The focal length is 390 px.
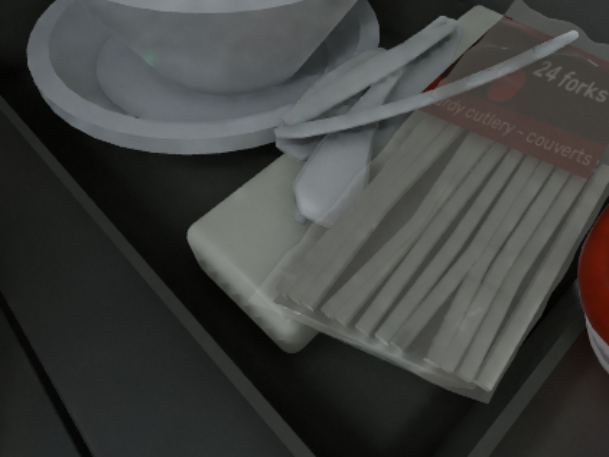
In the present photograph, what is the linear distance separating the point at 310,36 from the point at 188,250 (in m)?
0.115

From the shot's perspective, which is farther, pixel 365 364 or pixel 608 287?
pixel 365 364

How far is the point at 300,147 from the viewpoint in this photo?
172mm

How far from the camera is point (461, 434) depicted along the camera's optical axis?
4.97 inches

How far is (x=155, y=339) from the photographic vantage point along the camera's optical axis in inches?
6.66

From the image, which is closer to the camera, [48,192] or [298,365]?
[298,365]

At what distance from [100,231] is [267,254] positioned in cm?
10.3

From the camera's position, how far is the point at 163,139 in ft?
0.579

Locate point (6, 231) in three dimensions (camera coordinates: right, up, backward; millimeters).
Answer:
(-146, -2, -204)

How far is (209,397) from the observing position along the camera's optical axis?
0.508 feet

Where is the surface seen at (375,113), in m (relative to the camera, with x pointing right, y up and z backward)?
(0.029, 0.046, -0.159)

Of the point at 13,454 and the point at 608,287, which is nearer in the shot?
the point at 608,287

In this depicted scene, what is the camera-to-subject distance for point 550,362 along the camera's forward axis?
117 millimetres

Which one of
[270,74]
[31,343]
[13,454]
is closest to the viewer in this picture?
[13,454]

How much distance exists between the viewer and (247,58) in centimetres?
18.2

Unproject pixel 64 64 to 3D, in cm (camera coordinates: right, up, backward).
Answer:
(-12.4, 8.5, -21.6)

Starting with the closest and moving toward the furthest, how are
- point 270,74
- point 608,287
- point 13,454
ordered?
point 608,287 < point 13,454 < point 270,74

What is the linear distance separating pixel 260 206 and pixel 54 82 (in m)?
0.124

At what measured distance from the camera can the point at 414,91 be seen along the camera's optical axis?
0.617ft

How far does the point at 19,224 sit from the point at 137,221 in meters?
0.060

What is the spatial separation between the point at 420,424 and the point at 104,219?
0.467 ft

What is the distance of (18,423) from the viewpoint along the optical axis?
0.151m

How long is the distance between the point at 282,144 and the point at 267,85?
63 mm
